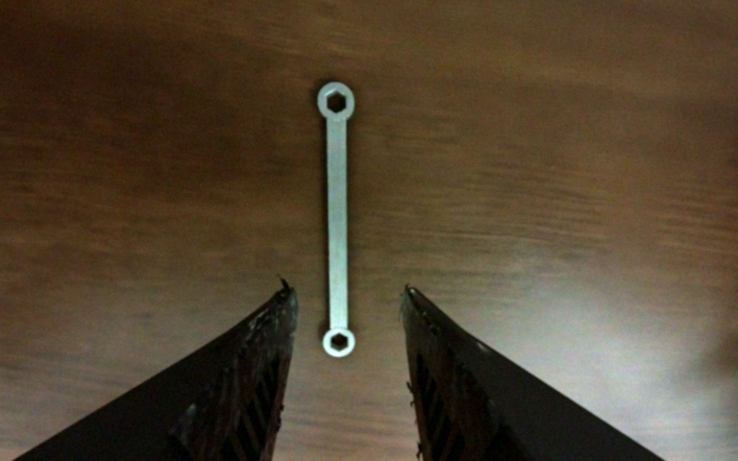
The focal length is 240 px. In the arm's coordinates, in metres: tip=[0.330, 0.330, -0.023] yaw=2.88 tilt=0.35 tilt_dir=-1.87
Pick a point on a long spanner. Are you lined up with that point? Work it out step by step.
Long spanner: at (336, 146)
Spot straight below the gripper: (353, 258)
Error right in the image ≈ -0.011 m
Error up in the image ≈ 0.069 m
Image right, in the arm's axes = (cos(yaw), sin(yaw)) = (cos(2.88), sin(2.88)) = (-0.966, 0.259)
Image up, in the arm's axes = (-sin(yaw), cos(yaw)) = (-0.259, -0.966)
Move = error right × image right + error up × image up = -0.011 × (-0.966, 0.259) + 0.069 × (-0.259, -0.966) = (-0.007, -0.070) m
Goal = tip + move = (0.330, 0.330) + (-0.007, -0.070) = (0.323, 0.260) m
Distance to move = √((-0.007)² + (-0.070)²) = 0.070 m
Lined up (within 0.02 m)? 0.070 ≥ 0.02, so no
